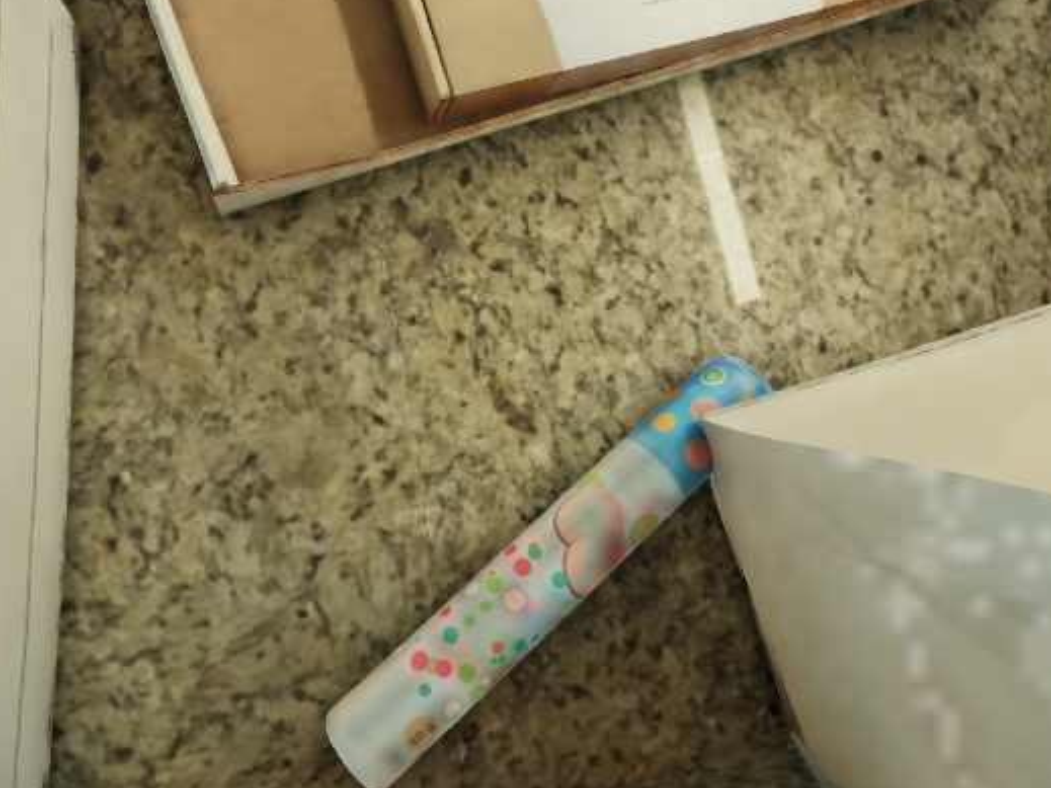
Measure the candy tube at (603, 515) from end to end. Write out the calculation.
Physical span ≈ 21.9 cm
Edges: (344, 762), (756, 370)
Span in the image = √((756 − 344)² + (762 − 370)²) = 569 px
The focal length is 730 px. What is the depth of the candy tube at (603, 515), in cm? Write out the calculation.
Depth = focal length × physical span / span in the image = 730 × 21.9 / 569 = 28.1 cm
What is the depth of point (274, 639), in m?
0.293
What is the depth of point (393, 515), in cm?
30.5
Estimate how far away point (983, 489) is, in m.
0.146
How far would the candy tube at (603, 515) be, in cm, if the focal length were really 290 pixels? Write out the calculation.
Depth = focal length × physical span / span in the image = 290 × 21.9 / 569 = 11.2 cm
